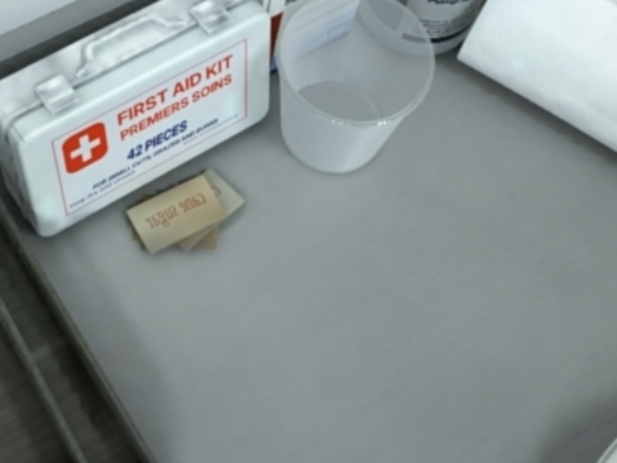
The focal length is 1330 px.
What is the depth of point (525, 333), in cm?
97.7
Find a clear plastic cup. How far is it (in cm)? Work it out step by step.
Pixel: (333, 70)
Endpoints: (284, 139), (400, 3)
Size in pixels = sqrt((400 - 284)^2 + (139 - 3)^2) = 179 px
True size: about 13.5 cm
Distance from the camera = focal length * true size / size in pixels = 1330 * 13.5 / 179 = 100.3 cm
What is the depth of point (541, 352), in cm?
97.2
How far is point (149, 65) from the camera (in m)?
0.89
